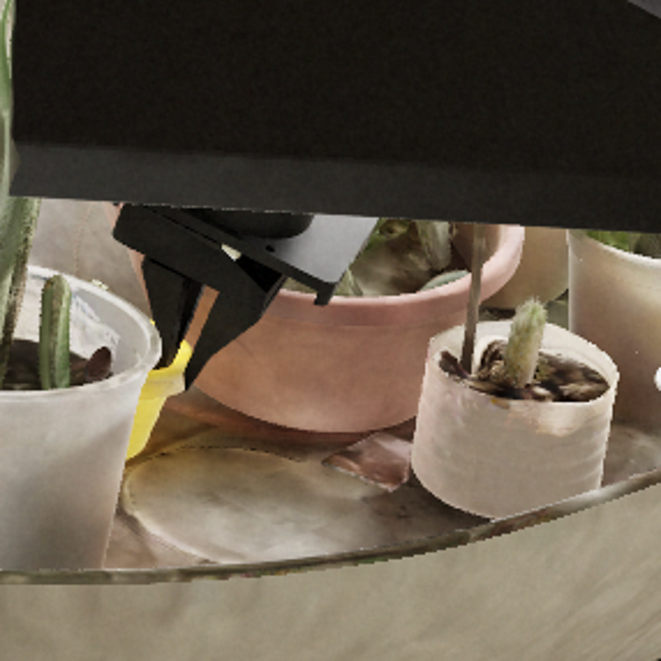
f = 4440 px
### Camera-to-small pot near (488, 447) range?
About 6.3 feet

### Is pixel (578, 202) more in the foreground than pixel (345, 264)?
Yes

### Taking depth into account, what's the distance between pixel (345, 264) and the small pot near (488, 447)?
About 0.4 feet

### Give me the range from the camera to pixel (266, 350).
About 6.4 feet

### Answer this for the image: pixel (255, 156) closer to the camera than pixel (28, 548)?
Yes

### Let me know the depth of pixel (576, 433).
About 6.3 feet

